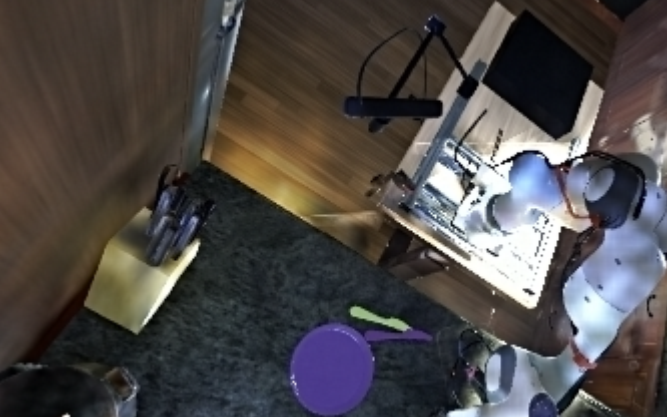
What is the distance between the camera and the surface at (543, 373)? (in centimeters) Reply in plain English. It's roughly 89 centimeters from the lens.
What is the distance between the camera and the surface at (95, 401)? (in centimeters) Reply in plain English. It's roughly 71 centimeters from the lens.
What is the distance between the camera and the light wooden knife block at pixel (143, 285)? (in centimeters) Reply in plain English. It's roughly 92 centimeters from the lens.
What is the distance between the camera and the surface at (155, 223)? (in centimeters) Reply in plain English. It's roughly 88 centimeters from the lens.
